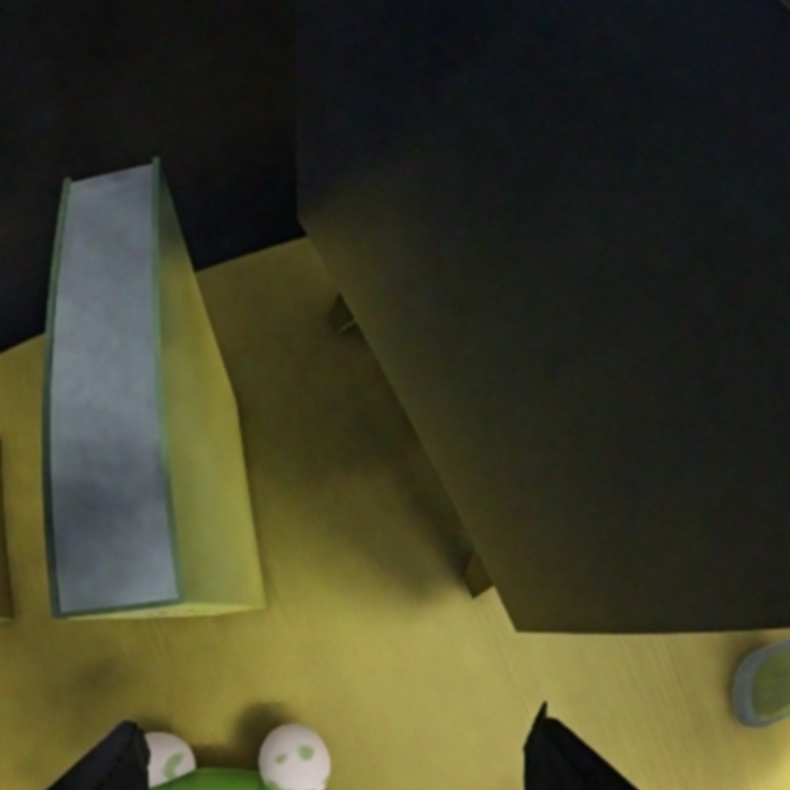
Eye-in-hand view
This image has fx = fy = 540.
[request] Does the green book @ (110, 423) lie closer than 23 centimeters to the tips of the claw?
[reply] Yep
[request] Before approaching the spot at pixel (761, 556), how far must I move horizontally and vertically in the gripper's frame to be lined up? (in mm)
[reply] It's 103 millimeters to the right and 25 millimeters up.
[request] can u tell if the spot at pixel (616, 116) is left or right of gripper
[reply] My answer: right.
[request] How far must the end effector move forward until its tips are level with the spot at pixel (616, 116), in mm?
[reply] The spot at pixel (616, 116) is 51 millimeters ahead.
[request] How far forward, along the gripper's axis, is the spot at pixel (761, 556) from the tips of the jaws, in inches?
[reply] 0.8 inches ahead.
